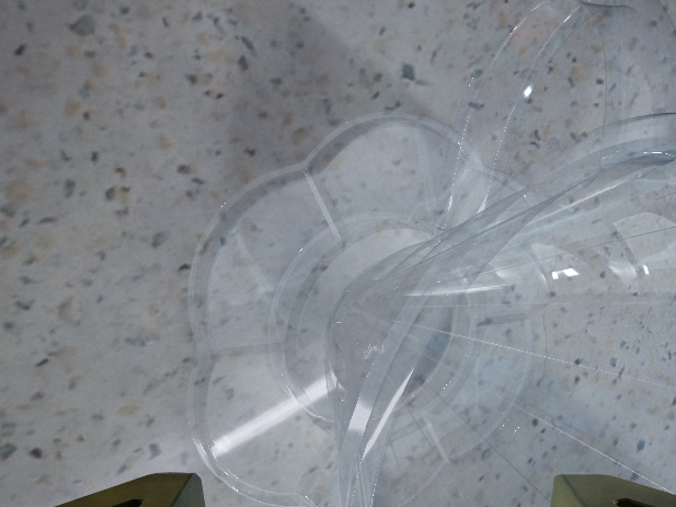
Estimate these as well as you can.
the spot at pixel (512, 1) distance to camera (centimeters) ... 19
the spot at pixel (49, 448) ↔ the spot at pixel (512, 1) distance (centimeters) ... 14
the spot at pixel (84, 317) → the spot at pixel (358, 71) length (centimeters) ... 8
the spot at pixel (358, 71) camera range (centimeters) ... 18
